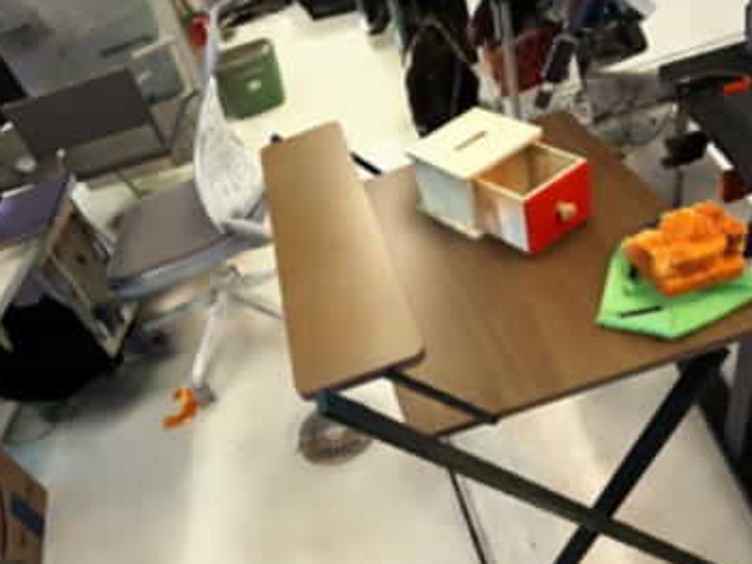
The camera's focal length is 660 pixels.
[INFO] the wooden box at <457, 189> width: 18.2 centimeters
[INFO] the wooden box at <457, 189> real-world length: 29.2 centimeters
[INFO] farther target (the chunky orange toy at <665, 262>, the chair at <176, 219>): the chair
